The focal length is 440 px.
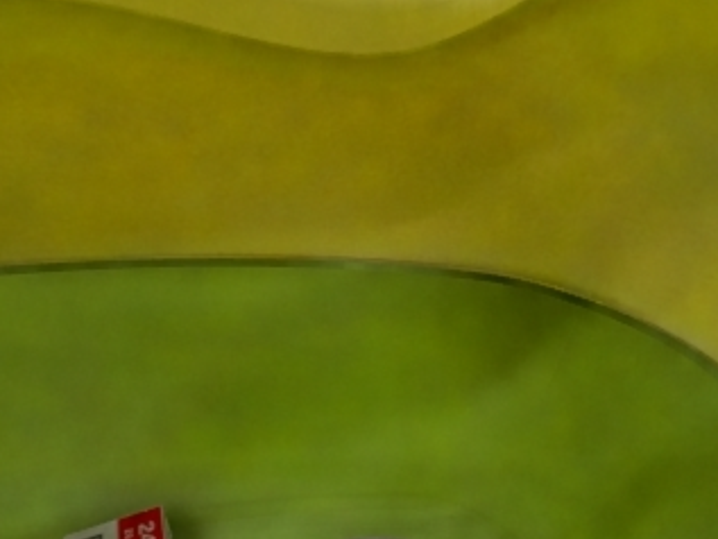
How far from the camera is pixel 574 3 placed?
85 millimetres

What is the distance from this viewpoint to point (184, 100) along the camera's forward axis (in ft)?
0.297

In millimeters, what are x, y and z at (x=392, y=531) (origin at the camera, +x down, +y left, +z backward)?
(92, -11, -139)

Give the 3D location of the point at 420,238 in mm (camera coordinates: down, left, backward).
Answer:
(-6, -16, -118)

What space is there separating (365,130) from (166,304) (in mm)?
68

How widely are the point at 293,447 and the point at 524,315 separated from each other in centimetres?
8.2

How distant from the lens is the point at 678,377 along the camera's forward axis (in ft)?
0.346

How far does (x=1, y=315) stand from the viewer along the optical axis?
103 mm

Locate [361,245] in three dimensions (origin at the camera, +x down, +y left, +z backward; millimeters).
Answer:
(-4, 0, -119)

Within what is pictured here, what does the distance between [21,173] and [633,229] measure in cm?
13.4

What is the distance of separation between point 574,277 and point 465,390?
0.046 metres

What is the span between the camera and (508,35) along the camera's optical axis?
0.292ft

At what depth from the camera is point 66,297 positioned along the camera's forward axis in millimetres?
107

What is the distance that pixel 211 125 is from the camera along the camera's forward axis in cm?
9.5

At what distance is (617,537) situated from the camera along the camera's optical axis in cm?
11.1

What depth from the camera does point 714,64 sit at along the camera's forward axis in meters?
0.084

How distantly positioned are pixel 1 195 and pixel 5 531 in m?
0.098
